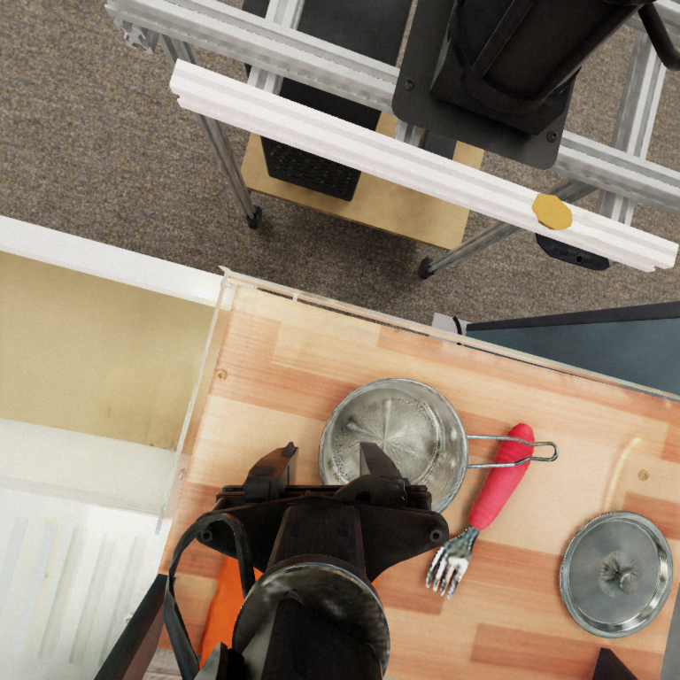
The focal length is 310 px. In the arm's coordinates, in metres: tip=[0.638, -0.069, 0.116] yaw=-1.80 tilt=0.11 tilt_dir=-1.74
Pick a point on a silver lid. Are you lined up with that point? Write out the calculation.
Silver lid: pixel (629, 585)
Spot straight below the gripper: (325, 448)
Gap right in the image ~ 0.223 m
Gap up in the image ~ -0.105 m
Image right, in the arm's axes = (cos(yaw), sin(yaw)) = (cos(-1.80), sin(-1.80)) = (-0.227, -0.974)
Image up, in the arm's axes = (-sin(yaw), cos(yaw)) = (0.974, -0.227)
Move = gap right * image right + gap up * image up = 0.223 * (-0.227, -0.974) + (-0.105) * (0.974, -0.227) = (-0.153, -0.193) m
New position = tip + move = (0.638, -0.069) + (-0.153, -0.193) = (0.485, -0.262) m
Length of the move = sqrt((-0.153)**2 + (-0.193)**2) = 0.246 m
Lined up (within 0.02 m)? 0.246 >= 0.02, so no
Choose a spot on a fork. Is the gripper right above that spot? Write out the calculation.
Fork: pixel (501, 488)
Spot straight below the gripper: (325, 448)
Gap right in the image ~ 0.120 m
Gap up in the image ~ -0.027 m
Image right, in the arm's axes = (cos(yaw), sin(yaw)) = (cos(-1.80), sin(-1.80)) = (-0.227, -0.974)
Image up, in the arm's axes = (-sin(yaw), cos(yaw)) = (0.974, -0.227)
Move = gap right * image right + gap up * image up = 0.120 * (-0.227, -0.974) + (-0.027) * (0.974, -0.227) = (-0.054, -0.111) m
New position = tip + move = (0.638, -0.069) + (-0.054, -0.111) = (0.584, -0.180) m
Length of the move = sqrt((-0.054)**2 + (-0.111)**2) = 0.123 m
Lined up (within 0.02 m)? 0.123 >= 0.02, so no
